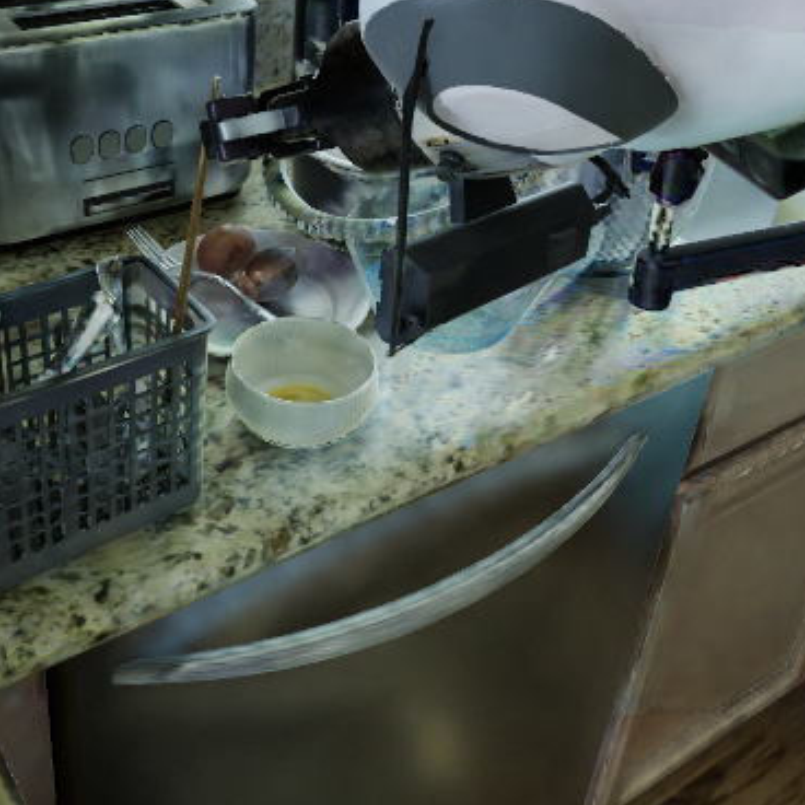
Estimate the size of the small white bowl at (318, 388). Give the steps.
Physical span ≈ 10.6 cm
Edge pixels: (225, 382), (377, 382)
Apparent span = 377 - 225 = 152 px
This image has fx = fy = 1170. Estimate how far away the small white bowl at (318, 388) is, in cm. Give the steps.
Distance from the camera = focal length · physical span / apparent span = 1170 · 10.6 / 152 = 81.6 cm
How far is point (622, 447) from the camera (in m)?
1.04
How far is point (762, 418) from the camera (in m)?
1.17
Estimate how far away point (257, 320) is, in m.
0.95
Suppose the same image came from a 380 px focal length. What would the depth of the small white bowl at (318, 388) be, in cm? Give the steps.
Distance from the camera = focal length · physical span / apparent span = 380 · 10.6 / 152 = 26.5 cm
